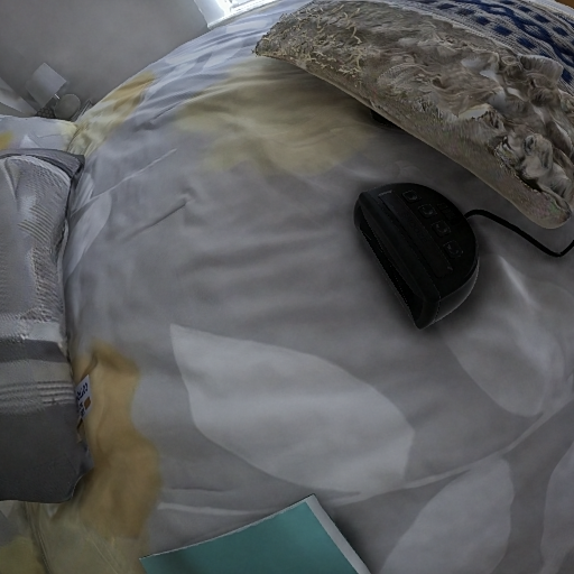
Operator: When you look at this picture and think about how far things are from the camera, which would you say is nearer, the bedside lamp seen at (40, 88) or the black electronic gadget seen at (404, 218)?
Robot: The black electronic gadget is nearer.
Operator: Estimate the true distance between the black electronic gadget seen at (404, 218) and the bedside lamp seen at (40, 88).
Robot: ~1508 mm
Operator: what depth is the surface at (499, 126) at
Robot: 107 mm, roughly.
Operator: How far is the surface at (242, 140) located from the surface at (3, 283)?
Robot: Straight line: 335 mm.
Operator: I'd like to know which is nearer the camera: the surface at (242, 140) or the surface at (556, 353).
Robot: the surface at (556, 353)
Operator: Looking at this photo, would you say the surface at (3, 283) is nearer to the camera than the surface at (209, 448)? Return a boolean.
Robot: false
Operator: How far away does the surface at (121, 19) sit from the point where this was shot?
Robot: 676 mm.
